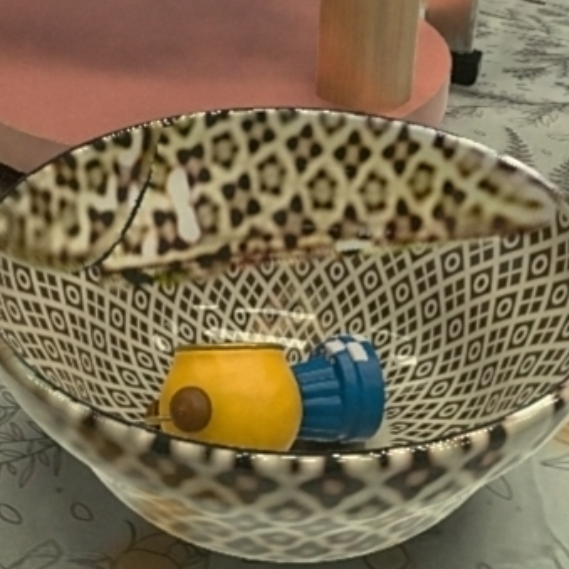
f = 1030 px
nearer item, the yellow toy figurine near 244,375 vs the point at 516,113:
yellow toy figurine near 244,375
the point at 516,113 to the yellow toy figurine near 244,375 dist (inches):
9.2
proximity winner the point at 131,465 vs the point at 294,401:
point at 131,465
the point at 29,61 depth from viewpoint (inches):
14.0
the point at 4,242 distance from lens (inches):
8.1
